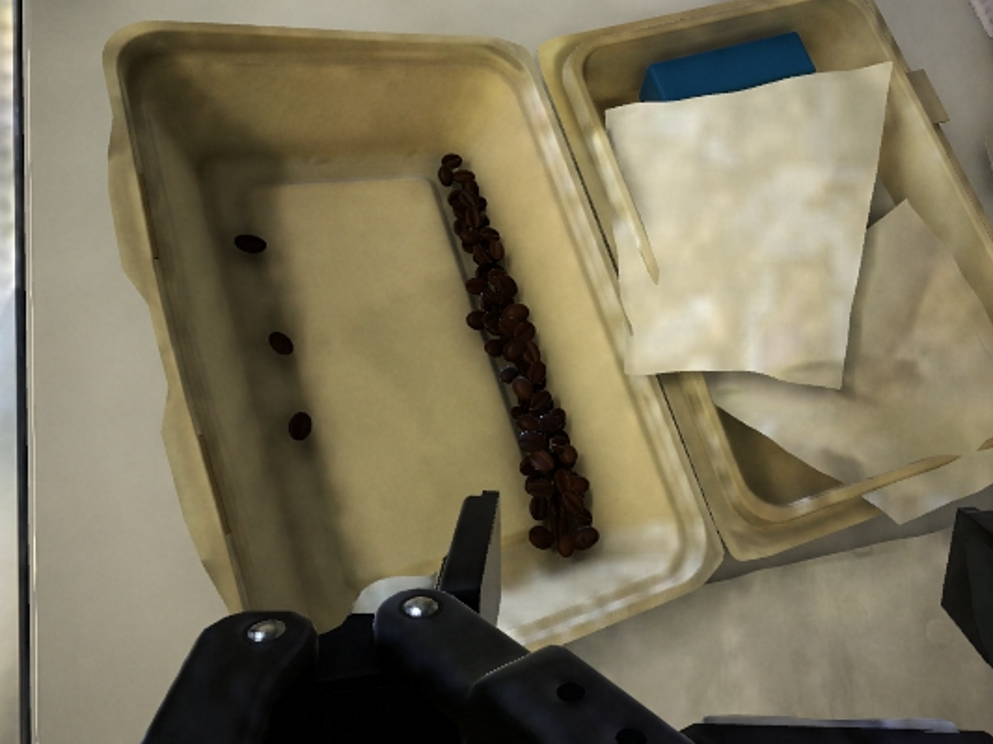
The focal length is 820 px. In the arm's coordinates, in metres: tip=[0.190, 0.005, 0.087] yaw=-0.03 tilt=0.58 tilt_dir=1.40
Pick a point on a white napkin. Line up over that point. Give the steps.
White napkin: pixel (798, 261)
Going straight down, the gripper lands at: (605, 571)
Error right in the picture ~ 0.067 m
Error up in the picture ~ 0.114 m
Picture right, in the arm's axes = (cos(yaw), sin(yaw)) = (cos(-0.03), sin(-0.03)) = (1.000, -0.030)
Picture up, in the arm's axes = (-sin(yaw), cos(yaw)) = (0.030, 1.000)
Move = error right * picture right + error up * picture up = 0.067 * (1.000, -0.030) + 0.114 * (0.030, 1.000) = (0.070, 0.112) m
Target = tip + move = (0.190, 0.005) + (0.070, 0.112) = (0.260, 0.117) m
Distance to move = sqrt(0.070**2 + 0.112**2) = 0.132 m
Lined up to begin with (within 0.02 m)? 0.132 >= 0.02, so no
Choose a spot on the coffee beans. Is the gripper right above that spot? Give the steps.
Coffee beans: pixel (522, 357)
Going straight down, the gripper lands at: (605, 571)
Error right in the picture ~ -0.035 m
Error up in the picture ~ 0.083 m
Picture right, in the arm's axes = (cos(yaw), sin(yaw)) = (cos(-0.03), sin(-0.03)) = (1.000, -0.030)
Picture up, in the arm's axes = (-sin(yaw), cos(yaw)) = (0.030, 1.000)
Move = error right * picture right + error up * picture up = -0.035 * (1.000, -0.030) + 0.083 * (0.030, 1.000) = (-0.033, 0.084) m
Target = tip + move = (0.190, 0.005) + (-0.033, 0.084) = (0.157, 0.089) m
Distance to move = sqrt((-0.033)**2 + 0.084**2) = 0.090 m
Lined up (within 0.02 m)? 0.090 >= 0.02, so no
